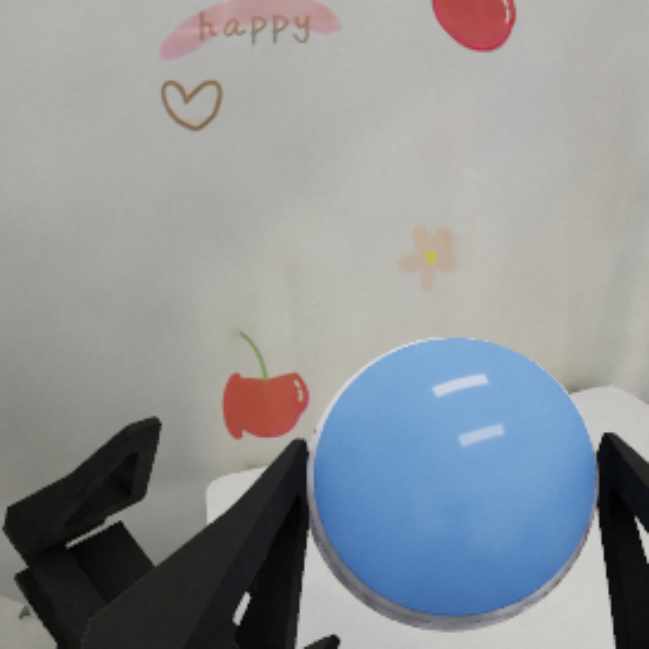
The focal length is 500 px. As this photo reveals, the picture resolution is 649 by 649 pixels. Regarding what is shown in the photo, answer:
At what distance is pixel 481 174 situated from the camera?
1.636 ft

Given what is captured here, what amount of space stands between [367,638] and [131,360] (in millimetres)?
343

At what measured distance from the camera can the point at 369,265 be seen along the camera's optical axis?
0.50 m

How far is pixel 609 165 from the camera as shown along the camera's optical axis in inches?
20.44

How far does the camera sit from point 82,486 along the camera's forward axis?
0.494 ft

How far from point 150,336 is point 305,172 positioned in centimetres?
21.9

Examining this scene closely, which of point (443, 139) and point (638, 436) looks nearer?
point (443, 139)

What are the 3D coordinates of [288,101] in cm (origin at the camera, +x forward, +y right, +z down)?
(43.5, -4.0, -20.8)

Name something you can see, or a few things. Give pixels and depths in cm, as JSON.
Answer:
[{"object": "round button", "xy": [410, 488], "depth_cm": 10.4}]

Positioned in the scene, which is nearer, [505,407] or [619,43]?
[505,407]

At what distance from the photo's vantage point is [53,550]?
0.17 m

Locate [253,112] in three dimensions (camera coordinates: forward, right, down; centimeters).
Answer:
(43.3, -7.2, -19.5)

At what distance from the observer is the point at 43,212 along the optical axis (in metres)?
0.42

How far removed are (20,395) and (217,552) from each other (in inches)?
19.82

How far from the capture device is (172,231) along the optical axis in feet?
1.49

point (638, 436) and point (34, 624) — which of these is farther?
point (638, 436)

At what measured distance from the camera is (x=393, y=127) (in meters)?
0.46

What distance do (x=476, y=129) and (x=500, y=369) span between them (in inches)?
17.30
